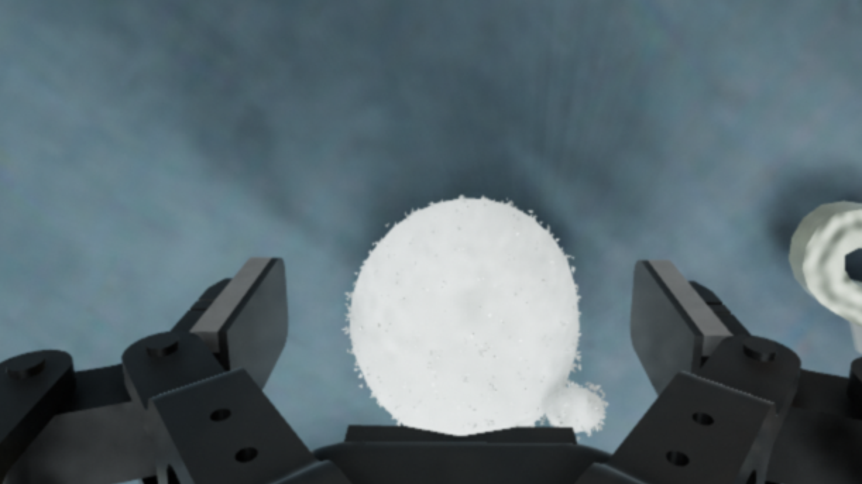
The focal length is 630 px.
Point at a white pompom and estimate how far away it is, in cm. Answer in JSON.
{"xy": [463, 274], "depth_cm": 13.5}
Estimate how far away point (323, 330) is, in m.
0.190
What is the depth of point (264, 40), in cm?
17.1
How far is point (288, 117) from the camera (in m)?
0.176
